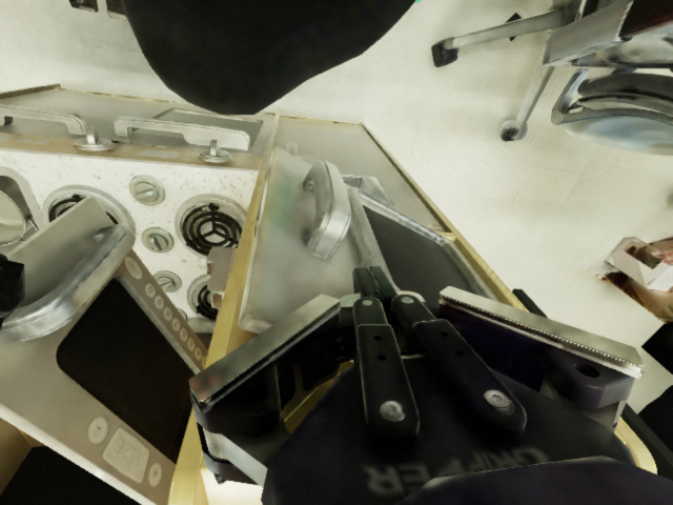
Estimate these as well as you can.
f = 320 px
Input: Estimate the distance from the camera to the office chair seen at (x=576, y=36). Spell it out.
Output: Fifty-two centimetres
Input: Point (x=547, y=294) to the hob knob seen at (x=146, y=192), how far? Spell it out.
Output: One hundred seventy-seven centimetres
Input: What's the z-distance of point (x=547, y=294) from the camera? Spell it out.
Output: One hundred fifty-nine centimetres
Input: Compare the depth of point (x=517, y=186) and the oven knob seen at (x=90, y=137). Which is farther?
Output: Point (x=517, y=186)
